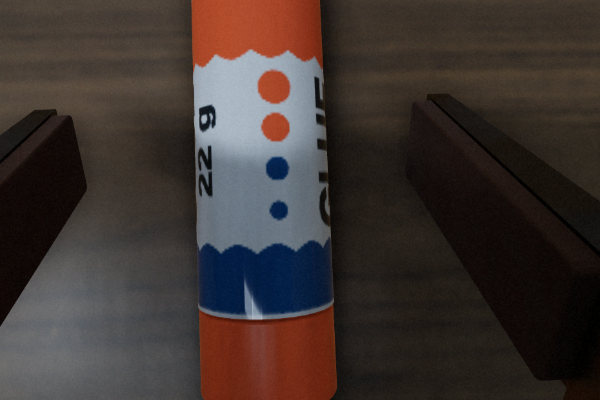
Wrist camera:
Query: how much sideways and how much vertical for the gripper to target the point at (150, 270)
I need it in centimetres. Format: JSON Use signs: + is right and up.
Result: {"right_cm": -2.3, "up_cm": -3.6}
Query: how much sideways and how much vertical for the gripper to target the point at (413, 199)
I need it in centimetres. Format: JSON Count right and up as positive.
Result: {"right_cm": 3.9, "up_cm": -2.2}
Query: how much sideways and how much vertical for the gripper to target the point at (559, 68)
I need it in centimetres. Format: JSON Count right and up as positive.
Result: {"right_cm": 7.7, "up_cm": 0.5}
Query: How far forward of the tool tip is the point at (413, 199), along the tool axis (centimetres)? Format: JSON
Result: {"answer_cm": 1.7}
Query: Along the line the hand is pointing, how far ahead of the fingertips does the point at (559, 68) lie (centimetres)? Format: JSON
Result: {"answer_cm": 3.2}
